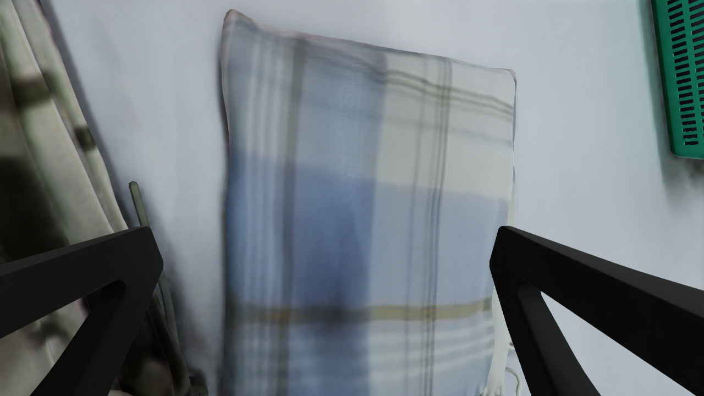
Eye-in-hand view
### what is distance between the point at (599, 66) and the green plastic basket at (662, 25)
a: 0.170m
b: 0.107m
b

### The point at (70, 180) — depth?
a: 0.069m
b: 0.114m
c: 0.189m
b

### How much distance separates the camera from the green plastic basket at (662, 25)?
a: 0.642m
b: 0.338m
b

### Looking at this photo, is the point at (147, 109) or the point at (482, 75) farther from where the picture was taken?
a: the point at (147, 109)
b: the point at (482, 75)
b

### Estimate the camera's range to the point at (5, 23).
a: 0.036m
b: 0.061m
c: 0.105m
c

### Which object lies further away from the lens, the point at (580, 89) or the point at (444, 224)?
a: the point at (580, 89)
b: the point at (444, 224)
a

### The point at (580, 89) to the point at (70, 180), how far?
a: 0.189m
b: 0.533m
c: 0.377m
d: 0.267m
c

### From this vantage point, how far off is the point at (599, 66)?
a: 0.670m
b: 0.310m
c: 1.446m
d: 3.119m
b

